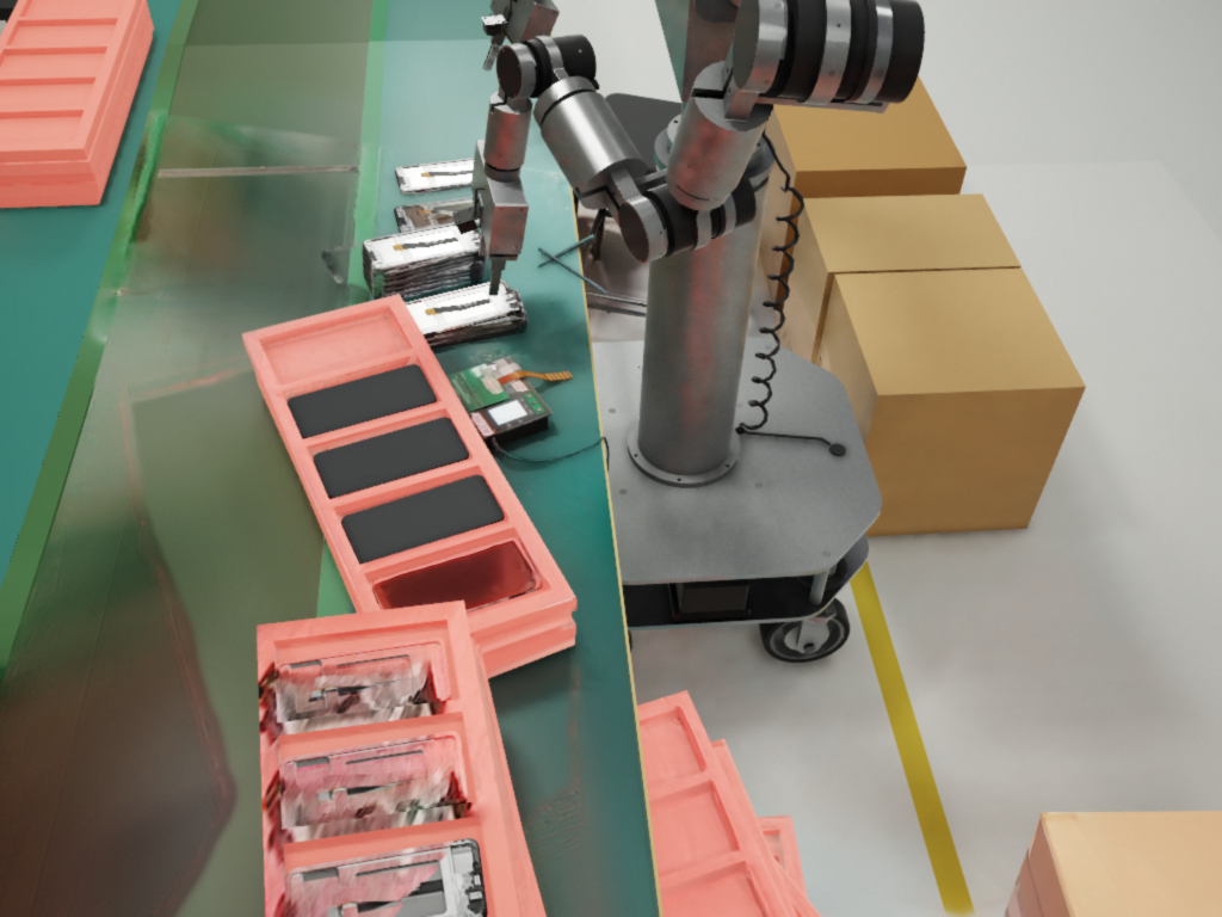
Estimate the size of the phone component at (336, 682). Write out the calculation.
Physical size: about 15.2 cm
Opposite edges: (276, 691), (448, 668)
Size in pixels = sqrt((448 - 276)^2 + (691 - 668)^2) = 174 px
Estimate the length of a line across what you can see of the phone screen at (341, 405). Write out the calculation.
Physical size: about 16.6 cm
Opposite edges: (293, 419), (428, 382)
Size in pixels = sqrt((428 - 293)^2 + (419 - 382)^2) = 140 px
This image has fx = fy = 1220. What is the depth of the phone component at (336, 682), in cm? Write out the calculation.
Depth = focal length * physical size / size in pixels = 1220 * 15.2 / 174 = 106.6 cm
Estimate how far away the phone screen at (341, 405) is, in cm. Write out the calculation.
Depth = focal length * physical size / size in pixels = 1220 * 16.6 / 140 = 144.7 cm
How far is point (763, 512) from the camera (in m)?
1.989
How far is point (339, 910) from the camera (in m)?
0.941
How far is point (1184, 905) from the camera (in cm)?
141.4
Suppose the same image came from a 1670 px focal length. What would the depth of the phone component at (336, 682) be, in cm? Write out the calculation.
Depth = focal length * physical size / size in pixels = 1670 * 15.2 / 174 = 145.9 cm
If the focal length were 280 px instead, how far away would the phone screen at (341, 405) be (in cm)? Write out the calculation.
Depth = focal length * physical size / size in pixels = 280 * 16.6 / 140 = 33.2 cm
